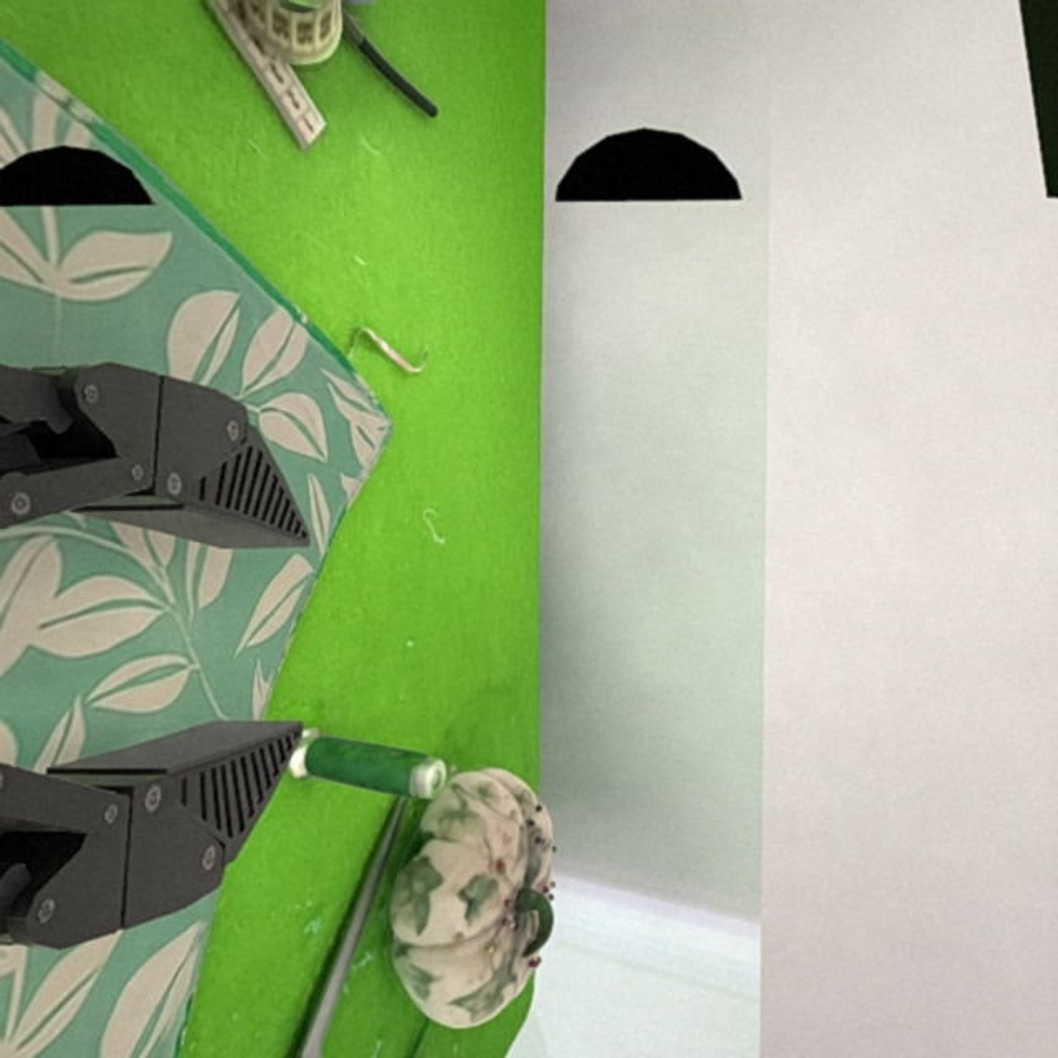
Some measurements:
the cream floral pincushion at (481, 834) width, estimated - 0.086 m
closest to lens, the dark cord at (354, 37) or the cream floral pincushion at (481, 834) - the dark cord
